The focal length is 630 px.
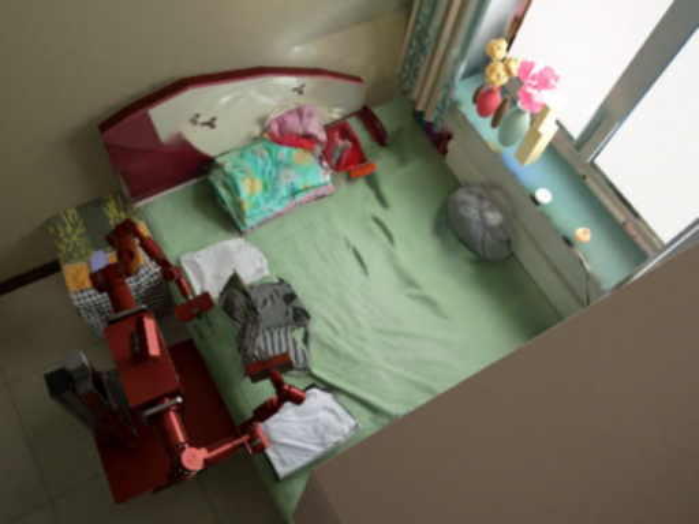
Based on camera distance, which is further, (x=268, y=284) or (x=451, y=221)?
(x=451, y=221)

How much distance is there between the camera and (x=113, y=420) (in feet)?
7.631

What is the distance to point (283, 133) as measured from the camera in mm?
2997

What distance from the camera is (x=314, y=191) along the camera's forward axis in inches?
121.92

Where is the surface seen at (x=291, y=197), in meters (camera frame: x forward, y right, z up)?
(2.996, -0.278, 0.311)

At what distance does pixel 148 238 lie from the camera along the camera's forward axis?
8.483 feet

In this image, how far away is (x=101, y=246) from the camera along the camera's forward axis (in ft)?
9.390

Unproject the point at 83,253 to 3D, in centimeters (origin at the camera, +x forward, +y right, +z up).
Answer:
(283.3, -120.3, 4.0)

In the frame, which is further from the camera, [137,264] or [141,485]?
[137,264]

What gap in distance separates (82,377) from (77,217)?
1185 millimetres

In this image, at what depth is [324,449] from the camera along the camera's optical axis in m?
2.473

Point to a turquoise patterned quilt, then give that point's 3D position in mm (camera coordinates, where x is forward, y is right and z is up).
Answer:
[260, 175], at (2946, -421, 408)

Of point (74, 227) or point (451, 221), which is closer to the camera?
point (74, 227)

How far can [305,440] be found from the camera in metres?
2.489

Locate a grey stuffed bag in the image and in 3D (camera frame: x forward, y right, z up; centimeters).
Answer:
(473, 221), at (300.7, 59.4, 19.4)

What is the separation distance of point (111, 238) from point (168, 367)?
0.744 m

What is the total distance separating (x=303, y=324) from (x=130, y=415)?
0.840 meters

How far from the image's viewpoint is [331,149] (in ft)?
10.423

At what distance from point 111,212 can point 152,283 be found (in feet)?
1.291
